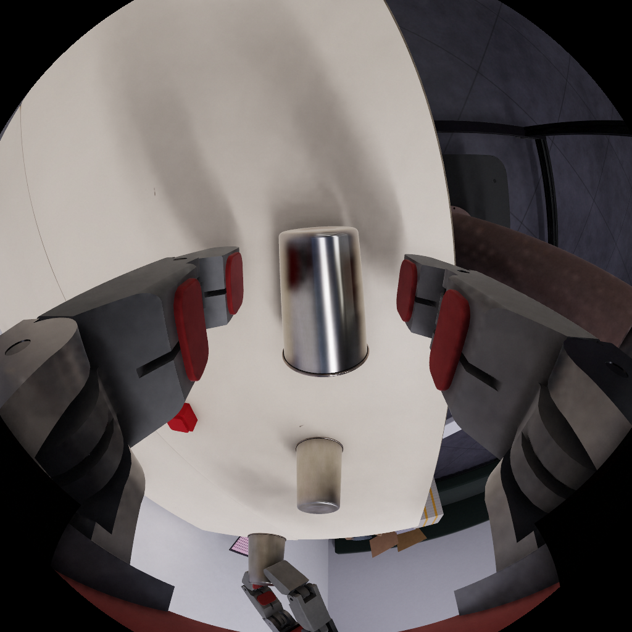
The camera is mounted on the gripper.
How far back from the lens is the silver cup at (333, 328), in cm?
13.8 cm.
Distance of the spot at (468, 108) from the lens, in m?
0.618 m.
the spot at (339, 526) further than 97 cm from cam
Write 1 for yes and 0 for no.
0
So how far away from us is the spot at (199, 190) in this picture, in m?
0.150 m.
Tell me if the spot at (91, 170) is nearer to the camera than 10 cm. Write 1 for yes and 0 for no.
0
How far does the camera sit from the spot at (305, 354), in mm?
147 mm.
